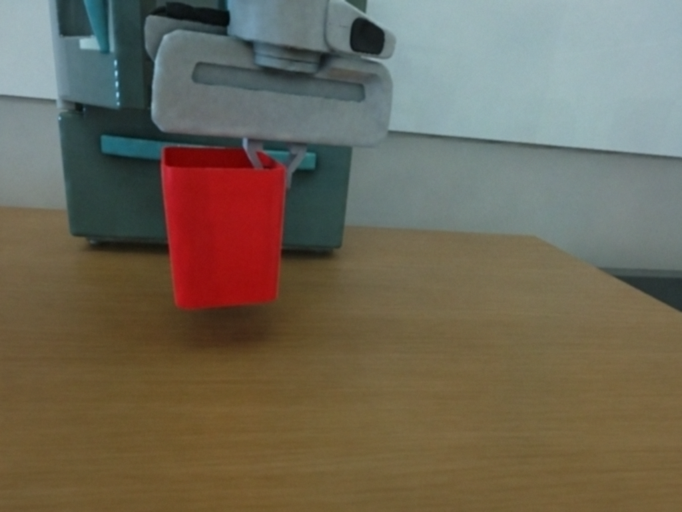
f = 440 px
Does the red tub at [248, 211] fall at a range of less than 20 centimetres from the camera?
No.
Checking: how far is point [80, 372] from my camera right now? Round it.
36 centimetres.
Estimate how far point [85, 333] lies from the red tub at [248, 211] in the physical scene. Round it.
21 centimetres.
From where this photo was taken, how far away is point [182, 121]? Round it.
34 centimetres.
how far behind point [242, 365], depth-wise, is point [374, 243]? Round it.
39 centimetres.
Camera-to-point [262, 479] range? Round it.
27 centimetres.
